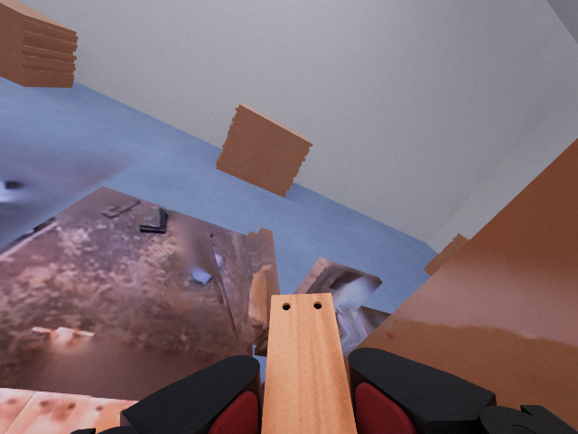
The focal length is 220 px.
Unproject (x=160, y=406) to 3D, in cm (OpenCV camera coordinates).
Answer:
(-5.1, 7.6, 8.7)

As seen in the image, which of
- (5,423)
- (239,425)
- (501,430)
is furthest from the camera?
(5,423)

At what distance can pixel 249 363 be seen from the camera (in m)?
0.113

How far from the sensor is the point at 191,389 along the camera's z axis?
9.6cm

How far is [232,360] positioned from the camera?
0.116 m

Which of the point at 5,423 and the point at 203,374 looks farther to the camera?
the point at 5,423

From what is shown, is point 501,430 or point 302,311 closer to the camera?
point 501,430

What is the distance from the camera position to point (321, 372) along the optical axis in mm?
114

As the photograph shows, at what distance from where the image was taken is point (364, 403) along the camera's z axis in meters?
0.096

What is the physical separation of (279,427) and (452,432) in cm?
6.8

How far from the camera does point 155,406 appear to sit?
0.087 metres

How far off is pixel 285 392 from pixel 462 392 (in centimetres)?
7.6

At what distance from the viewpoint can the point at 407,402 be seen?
8.3 cm

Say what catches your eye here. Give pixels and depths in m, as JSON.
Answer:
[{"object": "light wooden plank", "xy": [306, 353], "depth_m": 0.121}]

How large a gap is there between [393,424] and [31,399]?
28.1 centimetres

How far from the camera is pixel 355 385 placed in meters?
0.104

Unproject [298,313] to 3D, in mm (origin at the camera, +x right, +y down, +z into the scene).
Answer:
(6, 63, 141)

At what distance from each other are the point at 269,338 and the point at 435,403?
8.2cm
